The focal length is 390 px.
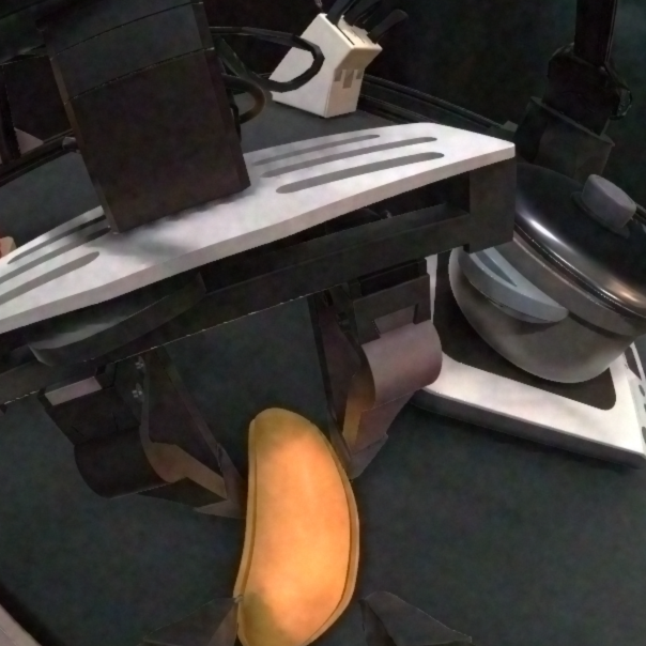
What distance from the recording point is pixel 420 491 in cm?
15.6

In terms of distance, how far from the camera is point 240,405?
0.17 meters

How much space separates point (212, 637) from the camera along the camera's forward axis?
5.9cm

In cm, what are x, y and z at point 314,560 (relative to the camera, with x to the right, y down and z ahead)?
(-0.2, 6.8, 9.8)

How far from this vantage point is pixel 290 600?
90 mm

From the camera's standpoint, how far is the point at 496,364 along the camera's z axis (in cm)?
16.7

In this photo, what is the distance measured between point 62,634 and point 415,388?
0.505 feet

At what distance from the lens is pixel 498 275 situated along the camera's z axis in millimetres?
137

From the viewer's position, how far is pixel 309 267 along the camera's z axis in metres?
0.08

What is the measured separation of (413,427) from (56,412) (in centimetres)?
15.1

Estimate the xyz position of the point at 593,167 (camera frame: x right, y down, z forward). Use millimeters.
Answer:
(333, -192, 375)

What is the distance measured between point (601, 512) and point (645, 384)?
0.09 m

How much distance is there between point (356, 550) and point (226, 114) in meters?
0.12

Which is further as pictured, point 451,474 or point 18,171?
point 18,171

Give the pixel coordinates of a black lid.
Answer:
(616, 249)

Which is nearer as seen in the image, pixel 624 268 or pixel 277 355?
pixel 624 268

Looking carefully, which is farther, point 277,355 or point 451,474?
point 277,355

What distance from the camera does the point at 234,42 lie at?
44.2cm
